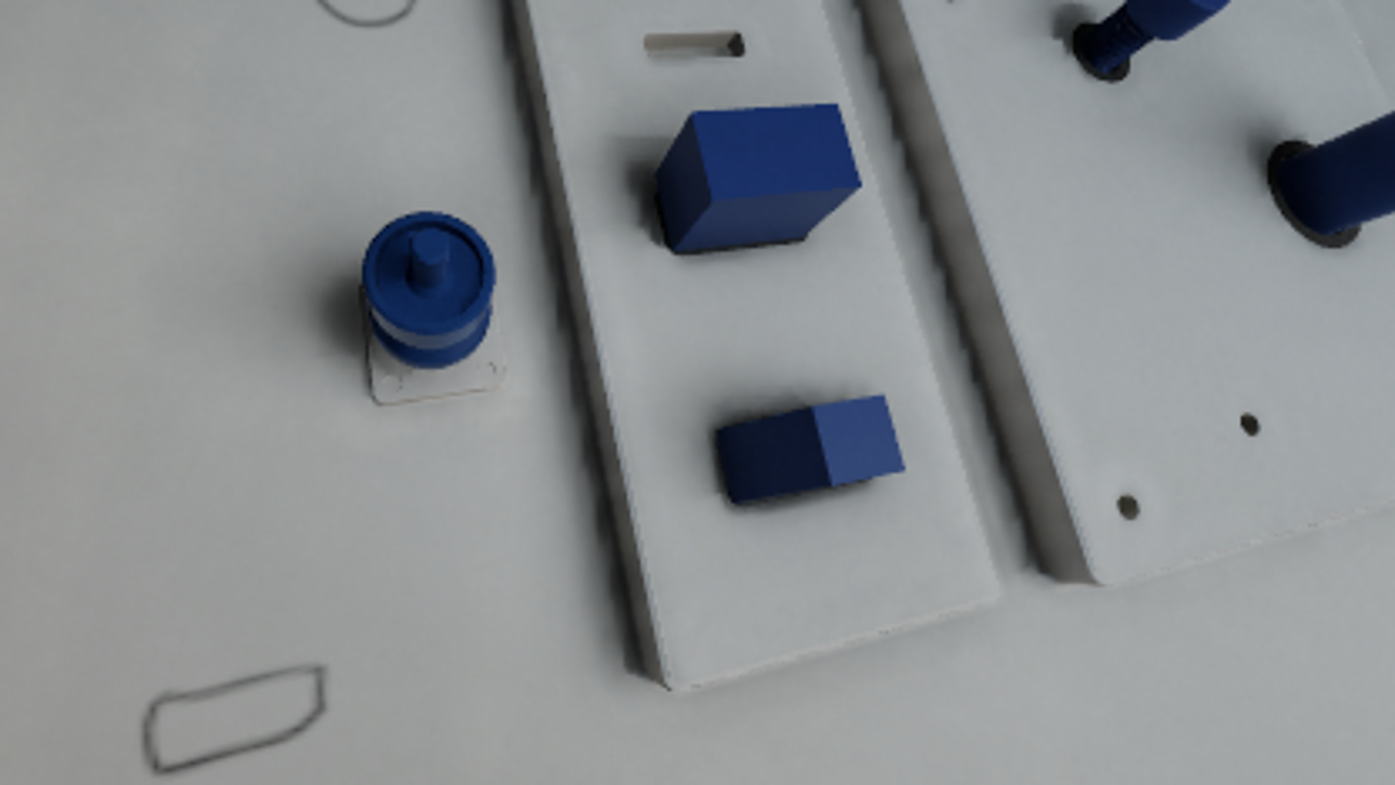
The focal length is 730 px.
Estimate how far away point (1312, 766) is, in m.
0.114
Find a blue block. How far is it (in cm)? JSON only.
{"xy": [789, 149], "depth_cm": 9.2}
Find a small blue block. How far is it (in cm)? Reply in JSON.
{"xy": [829, 444], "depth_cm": 8.2}
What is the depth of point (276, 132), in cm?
10.3
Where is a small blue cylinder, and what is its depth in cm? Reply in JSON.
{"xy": [430, 259], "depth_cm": 6.8}
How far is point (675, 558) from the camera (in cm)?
9.1
